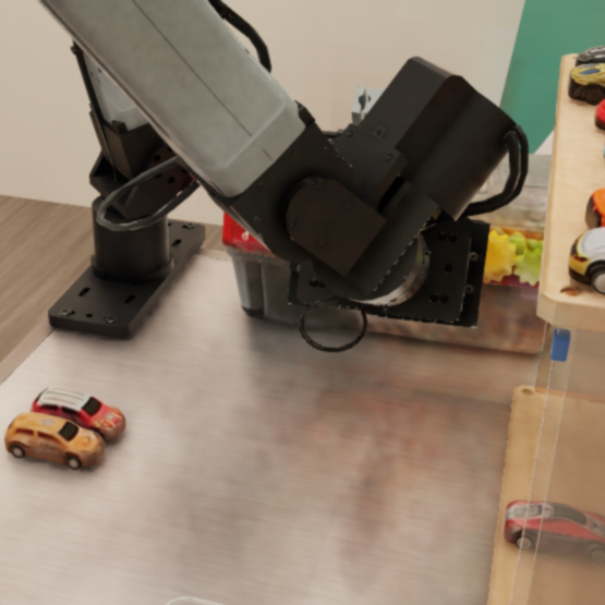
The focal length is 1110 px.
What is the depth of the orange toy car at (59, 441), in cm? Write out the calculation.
Real span ≈ 6.6 cm
Endpoints: (5, 430), (104, 451)
Apparent span = √((104 - 5)² + (451 - 430)²) = 101 px
Distance = focal length · real span / apparent span = 1110 · 6.6 / 101 = 72.5 cm
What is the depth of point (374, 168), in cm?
56.7
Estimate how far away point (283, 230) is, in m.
0.538
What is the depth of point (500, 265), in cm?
78.6
